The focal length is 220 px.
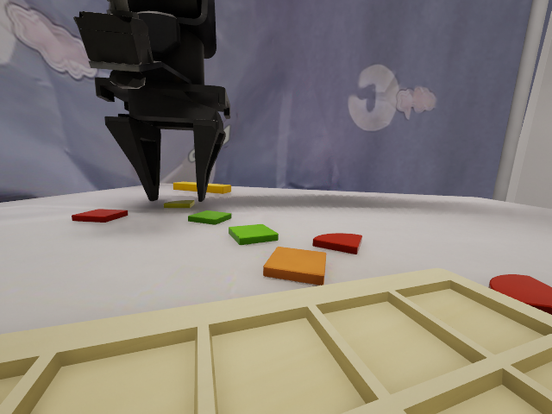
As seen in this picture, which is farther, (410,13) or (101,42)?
(410,13)

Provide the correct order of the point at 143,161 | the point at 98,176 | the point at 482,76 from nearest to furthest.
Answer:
the point at 143,161
the point at 98,176
the point at 482,76

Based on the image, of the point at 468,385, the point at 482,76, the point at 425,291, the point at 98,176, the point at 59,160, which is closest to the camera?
the point at 468,385

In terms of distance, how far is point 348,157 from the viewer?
0.497 metres

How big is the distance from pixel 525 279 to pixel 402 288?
0.060 metres

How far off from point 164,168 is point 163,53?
35.0cm

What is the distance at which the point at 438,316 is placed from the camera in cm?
6.6

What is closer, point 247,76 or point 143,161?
point 143,161

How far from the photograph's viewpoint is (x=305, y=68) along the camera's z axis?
1.419ft

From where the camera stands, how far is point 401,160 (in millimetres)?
517

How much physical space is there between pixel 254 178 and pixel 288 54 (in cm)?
26.2

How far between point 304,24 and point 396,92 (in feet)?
0.740

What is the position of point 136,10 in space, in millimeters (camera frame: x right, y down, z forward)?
(-114, -160, 183)

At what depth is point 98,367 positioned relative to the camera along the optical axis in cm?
4.5

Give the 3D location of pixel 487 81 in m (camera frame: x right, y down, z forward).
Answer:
(0.449, -0.266, 0.476)

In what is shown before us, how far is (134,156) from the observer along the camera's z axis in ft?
0.643

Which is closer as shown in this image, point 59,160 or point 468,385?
point 468,385

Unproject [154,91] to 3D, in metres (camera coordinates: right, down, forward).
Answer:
(-0.098, -0.093, 0.181)

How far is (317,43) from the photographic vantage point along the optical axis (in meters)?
0.416

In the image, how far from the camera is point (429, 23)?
0.434 meters

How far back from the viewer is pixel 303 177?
0.520 meters

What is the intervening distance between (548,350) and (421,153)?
562 millimetres

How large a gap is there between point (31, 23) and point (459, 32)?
69.0 centimetres
